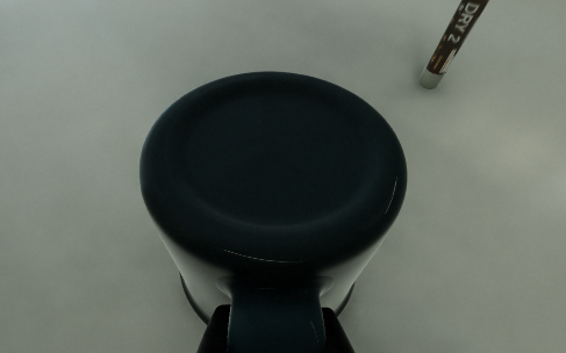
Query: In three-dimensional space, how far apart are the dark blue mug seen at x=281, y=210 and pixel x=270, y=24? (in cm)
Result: 29.1 cm
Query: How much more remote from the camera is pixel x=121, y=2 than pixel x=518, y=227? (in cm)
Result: 12.8 cm
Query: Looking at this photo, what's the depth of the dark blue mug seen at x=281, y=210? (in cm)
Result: 8.5 cm
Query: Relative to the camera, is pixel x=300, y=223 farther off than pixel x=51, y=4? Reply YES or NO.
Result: NO
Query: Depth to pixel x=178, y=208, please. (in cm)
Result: 8.0 cm
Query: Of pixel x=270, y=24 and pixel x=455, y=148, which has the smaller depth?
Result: Pixel x=455, y=148
